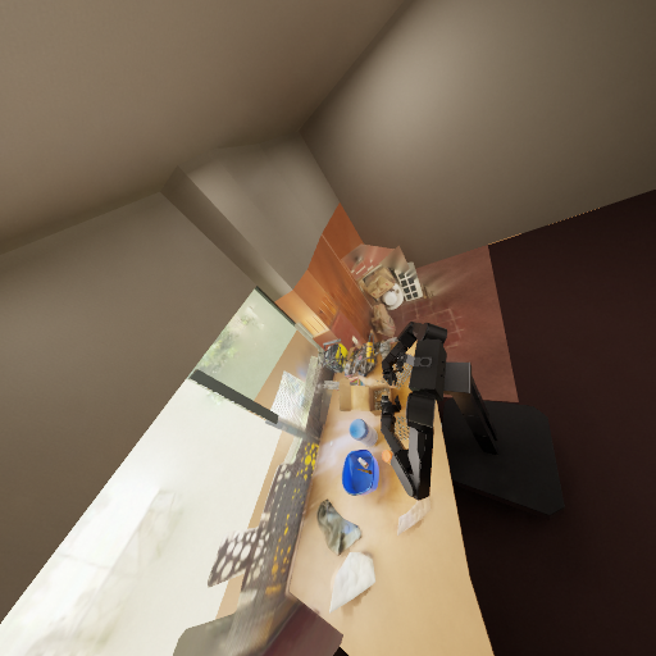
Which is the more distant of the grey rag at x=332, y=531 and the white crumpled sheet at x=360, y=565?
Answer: The grey rag is further.
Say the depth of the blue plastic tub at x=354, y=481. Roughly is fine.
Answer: Roughly 130 cm from the viewpoint.
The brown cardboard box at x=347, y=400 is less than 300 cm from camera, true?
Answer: Yes
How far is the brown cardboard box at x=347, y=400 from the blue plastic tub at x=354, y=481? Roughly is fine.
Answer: Close to 50 cm.
